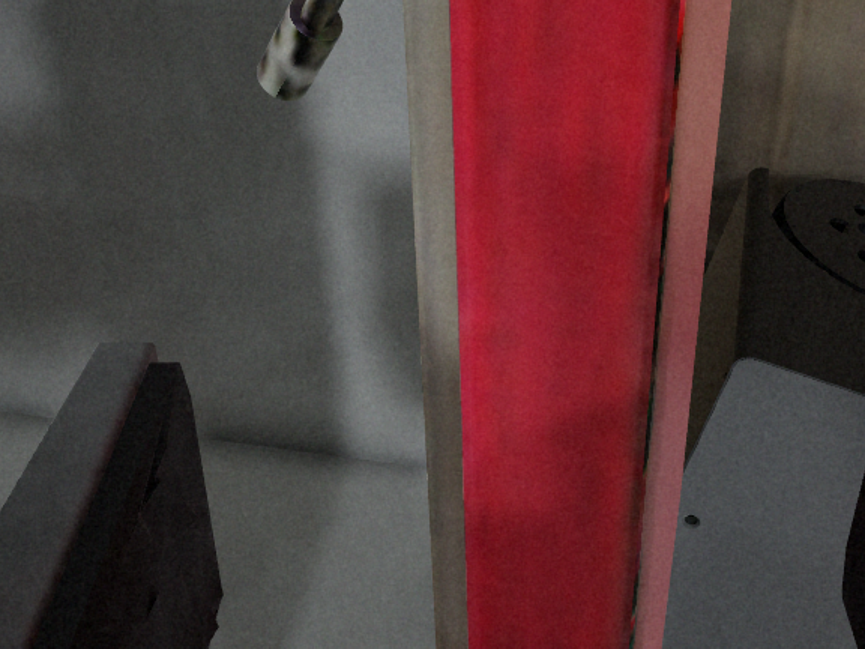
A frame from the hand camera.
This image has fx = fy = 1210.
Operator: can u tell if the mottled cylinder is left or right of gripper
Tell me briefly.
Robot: My answer: left.
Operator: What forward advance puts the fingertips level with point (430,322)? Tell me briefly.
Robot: Around 58 millimeters forward.
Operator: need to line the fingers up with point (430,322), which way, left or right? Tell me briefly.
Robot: My answer: left.
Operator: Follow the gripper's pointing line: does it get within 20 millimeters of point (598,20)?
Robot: No
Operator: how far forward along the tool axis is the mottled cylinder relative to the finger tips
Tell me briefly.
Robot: 64 millimeters more.
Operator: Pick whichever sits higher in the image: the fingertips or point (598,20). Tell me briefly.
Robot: Point (598,20) is higher in the image.
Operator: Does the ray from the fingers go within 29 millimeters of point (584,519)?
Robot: Yes
